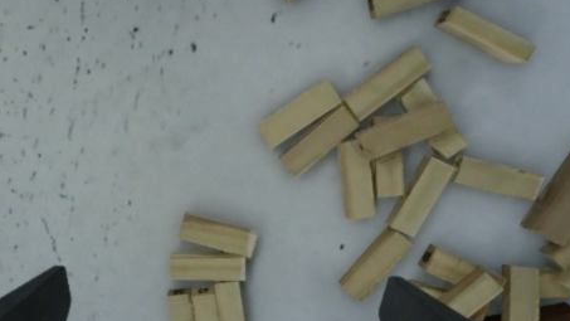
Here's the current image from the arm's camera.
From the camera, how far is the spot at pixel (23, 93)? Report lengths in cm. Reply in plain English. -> The spot at pixel (23, 93) appears at a camera distance of 23.3 cm.
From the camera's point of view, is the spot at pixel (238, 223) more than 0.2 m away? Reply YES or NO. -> YES
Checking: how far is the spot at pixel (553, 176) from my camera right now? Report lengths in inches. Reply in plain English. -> The range from the camera to the spot at pixel (553, 176) is 11.7 in.
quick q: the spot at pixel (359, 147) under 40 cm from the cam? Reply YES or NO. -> YES
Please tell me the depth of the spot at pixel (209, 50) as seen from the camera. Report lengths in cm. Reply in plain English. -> The distance from the camera to the spot at pixel (209, 50) is 24.9 cm.
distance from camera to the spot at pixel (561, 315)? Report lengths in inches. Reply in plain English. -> Along the camera's viewing axis, the spot at pixel (561, 315) is 11.9 in out.
